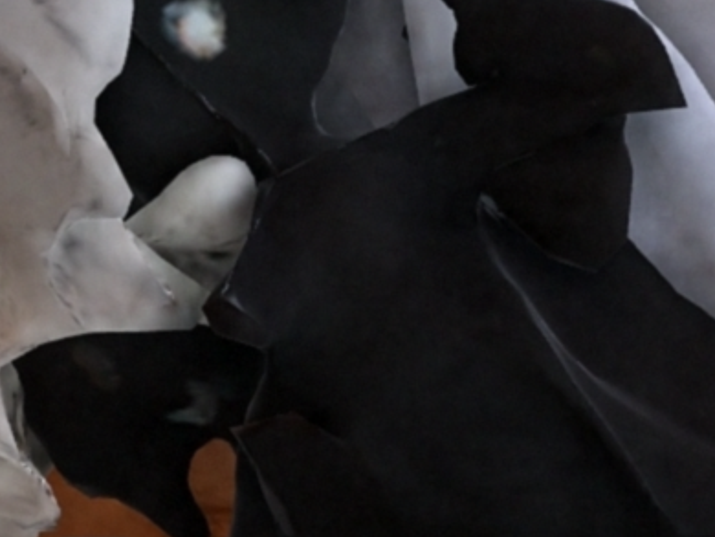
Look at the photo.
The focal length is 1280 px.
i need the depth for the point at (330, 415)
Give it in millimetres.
Depth: 158 mm.
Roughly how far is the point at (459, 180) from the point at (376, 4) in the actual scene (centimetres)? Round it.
Straight line: 3 cm.
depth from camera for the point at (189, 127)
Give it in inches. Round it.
Roughly 7 in.
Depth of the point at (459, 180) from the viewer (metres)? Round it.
It's roughly 0.18 m from the lens.
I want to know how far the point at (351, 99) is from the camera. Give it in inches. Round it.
About 8 in from the camera.
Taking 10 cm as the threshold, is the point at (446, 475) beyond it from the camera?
Yes
